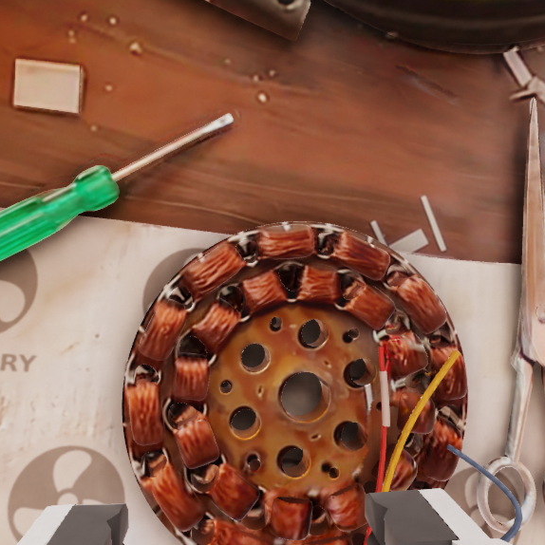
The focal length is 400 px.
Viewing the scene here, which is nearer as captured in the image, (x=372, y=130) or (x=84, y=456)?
(x=84, y=456)

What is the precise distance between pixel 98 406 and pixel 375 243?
0.411 feet

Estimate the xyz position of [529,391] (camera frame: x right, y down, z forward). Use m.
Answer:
(0.109, 0.050, 0.185)

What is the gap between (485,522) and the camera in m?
0.188

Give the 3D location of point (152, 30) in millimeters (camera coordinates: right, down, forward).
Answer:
(-51, -104, 161)

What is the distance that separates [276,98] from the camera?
6.77 inches

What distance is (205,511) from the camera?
0.149 metres

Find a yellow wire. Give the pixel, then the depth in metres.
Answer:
(405, 434), 0.152 metres

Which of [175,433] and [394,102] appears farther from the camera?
[394,102]

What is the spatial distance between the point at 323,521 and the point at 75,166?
6.73 inches

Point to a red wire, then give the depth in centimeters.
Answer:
(385,423), 15.0 centimeters

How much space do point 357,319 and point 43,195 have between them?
0.421ft

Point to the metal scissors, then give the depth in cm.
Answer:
(534,241), 18.4 cm

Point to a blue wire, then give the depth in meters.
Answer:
(517, 515), 0.140 meters

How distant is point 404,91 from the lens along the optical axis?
0.183 m

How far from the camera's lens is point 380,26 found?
0.573 ft

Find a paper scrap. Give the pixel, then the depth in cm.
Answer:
(50, 90), 15.2 cm

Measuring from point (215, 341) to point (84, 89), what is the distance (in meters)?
0.117

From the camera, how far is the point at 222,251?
145 mm

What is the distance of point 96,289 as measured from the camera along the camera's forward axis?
0.157 meters

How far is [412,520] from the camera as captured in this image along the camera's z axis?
7.3 cm

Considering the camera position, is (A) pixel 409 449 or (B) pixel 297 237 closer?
(B) pixel 297 237
